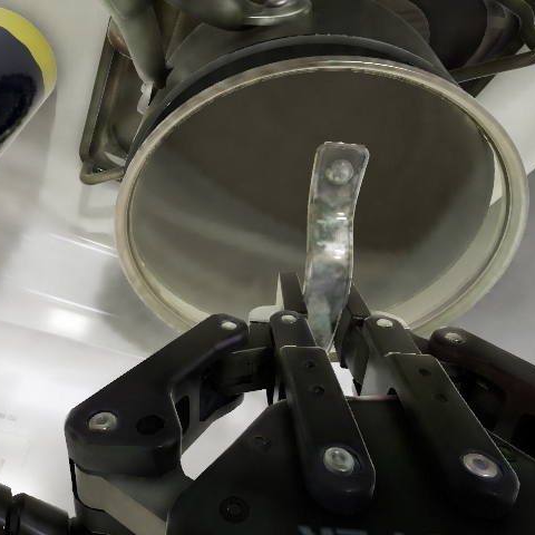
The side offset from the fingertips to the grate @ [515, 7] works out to 12.0 cm to the right.
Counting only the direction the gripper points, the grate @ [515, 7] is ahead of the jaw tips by 10.5 cm.
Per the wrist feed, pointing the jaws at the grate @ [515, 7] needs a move up.
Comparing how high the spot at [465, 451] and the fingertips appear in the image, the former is lower.
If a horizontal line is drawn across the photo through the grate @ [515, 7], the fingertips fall below it.
